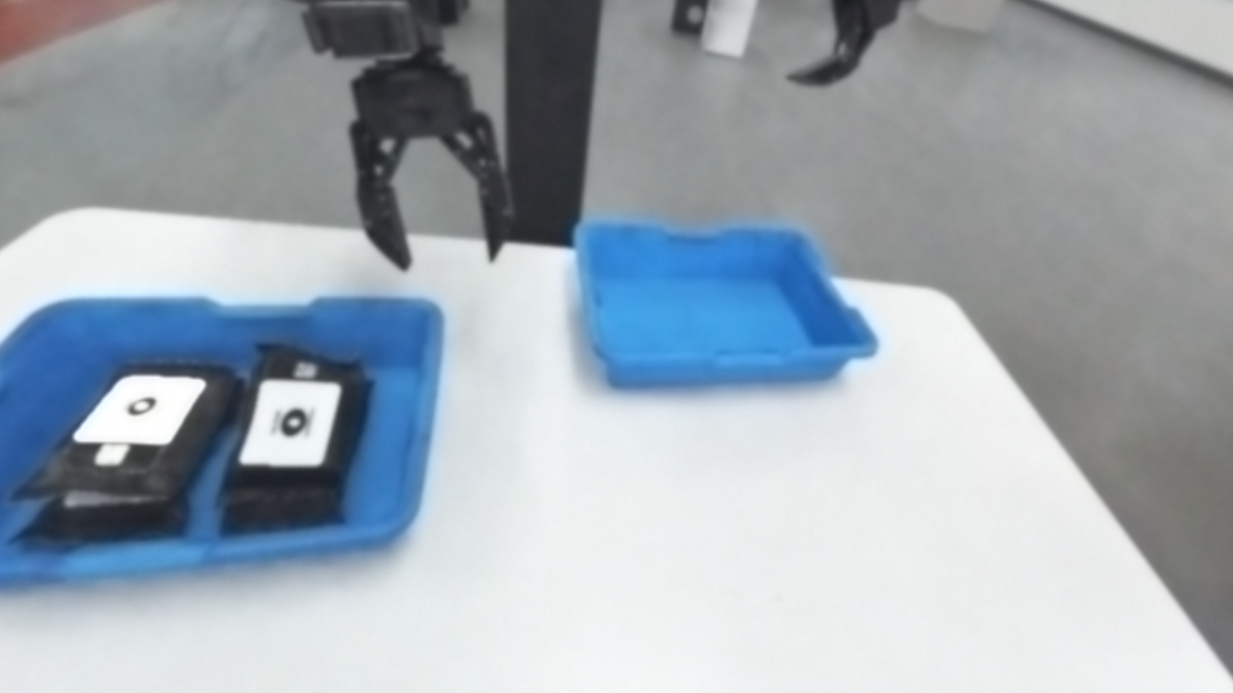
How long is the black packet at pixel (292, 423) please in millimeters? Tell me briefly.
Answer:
close to 121 mm
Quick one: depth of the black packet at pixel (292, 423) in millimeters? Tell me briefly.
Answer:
It's roughly 417 mm from the lens.
